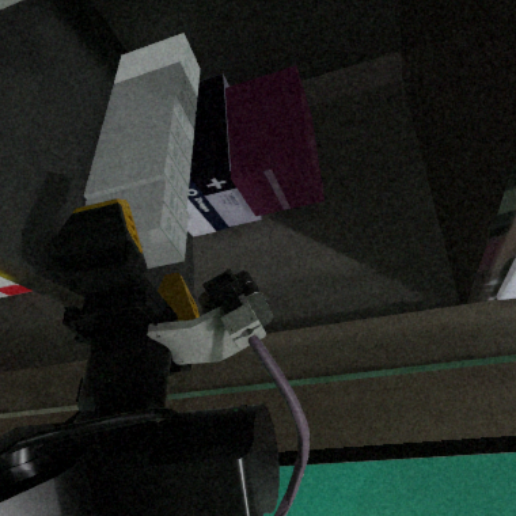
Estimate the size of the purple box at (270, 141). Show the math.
True size ≈ 15.7 cm
Edges: (259, 77), (282, 210)
Size in pixels = √((282 − 259)² + (210 − 77)²) = 135 px
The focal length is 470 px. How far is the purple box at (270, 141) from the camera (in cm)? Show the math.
Distance from the camera = focal length × true size / size in pixels = 470 × 15.7 / 135 = 54.7 cm
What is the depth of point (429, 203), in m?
0.56
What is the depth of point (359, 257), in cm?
56.7
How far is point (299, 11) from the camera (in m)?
0.54
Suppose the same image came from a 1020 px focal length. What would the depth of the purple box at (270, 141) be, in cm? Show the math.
Distance from the camera = focal length × true size / size in pixels = 1020 × 15.7 / 135 = 118.6 cm
